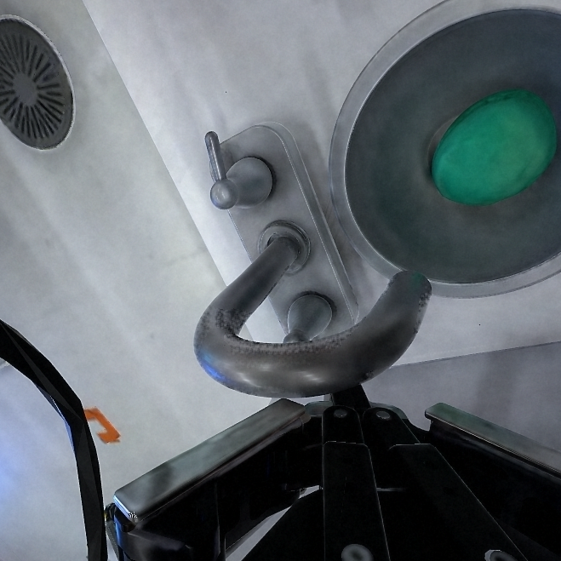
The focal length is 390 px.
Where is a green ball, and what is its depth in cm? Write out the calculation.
Position in the image: (502, 122)
Edges: (466, 108), (521, 191)
Size in pixels = sqrt((521 - 466)^2 + (191 - 108)^2) = 100 px
Physical size: about 5.9 cm
Depth = focal length * physical size / size in pixels = 390 * 5.9 / 100 = 23.0 cm
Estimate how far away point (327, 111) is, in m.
0.232
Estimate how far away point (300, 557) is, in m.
0.075
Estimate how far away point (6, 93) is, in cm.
80.5
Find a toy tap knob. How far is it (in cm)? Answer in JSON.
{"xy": [252, 180], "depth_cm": 22.4}
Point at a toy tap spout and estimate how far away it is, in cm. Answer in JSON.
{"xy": [282, 374], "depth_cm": 12.8}
